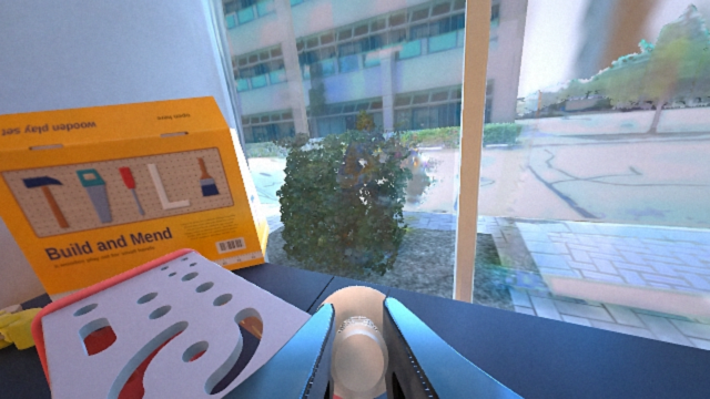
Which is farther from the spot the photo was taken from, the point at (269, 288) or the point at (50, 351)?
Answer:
The point at (269, 288) sits farther back.
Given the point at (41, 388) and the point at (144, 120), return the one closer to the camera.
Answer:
The point at (41, 388).
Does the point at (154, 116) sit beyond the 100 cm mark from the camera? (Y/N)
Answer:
N
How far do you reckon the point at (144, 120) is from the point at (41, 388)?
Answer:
About 40.5 cm apart.
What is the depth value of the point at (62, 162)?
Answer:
I'd say 39.8 cm.
